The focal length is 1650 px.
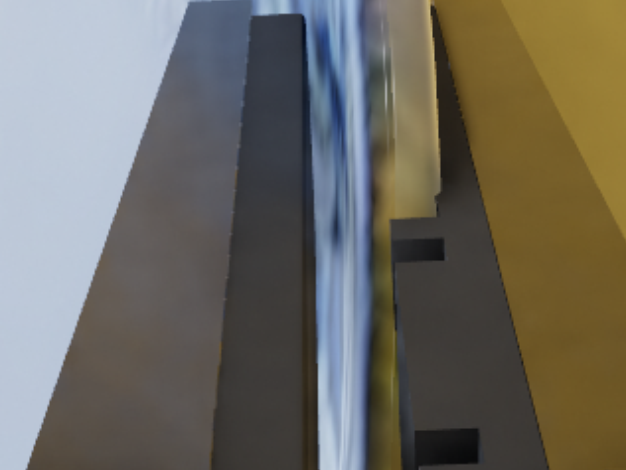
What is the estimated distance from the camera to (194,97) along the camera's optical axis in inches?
3.13

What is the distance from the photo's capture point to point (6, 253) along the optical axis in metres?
0.145

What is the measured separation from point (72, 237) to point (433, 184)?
6.9 centimetres

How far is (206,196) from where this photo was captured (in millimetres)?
69

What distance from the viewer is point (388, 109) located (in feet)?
0.223

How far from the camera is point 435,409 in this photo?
53mm

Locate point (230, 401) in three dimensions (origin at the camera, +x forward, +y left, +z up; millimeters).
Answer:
(54, 3, -5)

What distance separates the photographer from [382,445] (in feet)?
0.215

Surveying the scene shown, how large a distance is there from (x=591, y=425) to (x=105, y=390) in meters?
0.016

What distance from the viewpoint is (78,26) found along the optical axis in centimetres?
13.6

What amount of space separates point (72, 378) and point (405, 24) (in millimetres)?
23

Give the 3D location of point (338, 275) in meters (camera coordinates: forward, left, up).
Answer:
(0.086, -0.001, -0.002)

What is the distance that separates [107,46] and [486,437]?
8.5 centimetres

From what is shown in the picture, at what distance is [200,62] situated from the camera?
8.4 cm

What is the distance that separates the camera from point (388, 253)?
2.63 inches

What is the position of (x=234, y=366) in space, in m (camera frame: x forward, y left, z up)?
(0.056, 0.003, -0.004)
